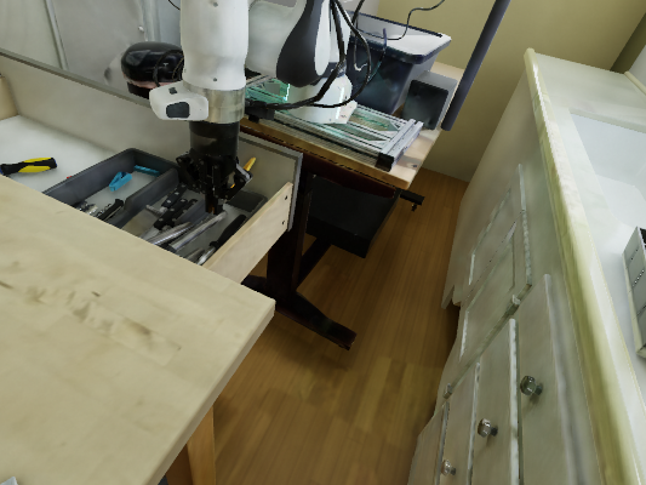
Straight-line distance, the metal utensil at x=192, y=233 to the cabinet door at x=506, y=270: 0.757 meters.
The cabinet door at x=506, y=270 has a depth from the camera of 0.958 meters.
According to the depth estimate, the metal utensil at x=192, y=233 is 0.677 meters from the camera.
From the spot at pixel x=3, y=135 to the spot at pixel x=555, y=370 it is 1.211 meters.
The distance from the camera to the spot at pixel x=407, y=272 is 1.816 meters.
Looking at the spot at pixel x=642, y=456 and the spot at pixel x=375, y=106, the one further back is the spot at pixel x=375, y=106.
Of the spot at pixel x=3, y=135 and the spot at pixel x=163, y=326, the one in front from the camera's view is the spot at pixel x=163, y=326.
